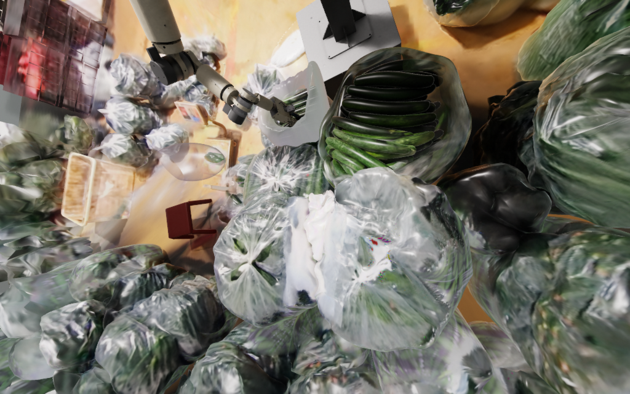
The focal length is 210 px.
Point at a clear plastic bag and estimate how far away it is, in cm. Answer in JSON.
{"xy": [405, 234], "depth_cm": 54.8}
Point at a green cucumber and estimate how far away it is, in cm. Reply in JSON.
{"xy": [370, 144], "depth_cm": 65.0}
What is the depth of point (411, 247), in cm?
51.9
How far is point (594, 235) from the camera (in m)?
0.56
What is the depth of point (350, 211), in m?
0.66
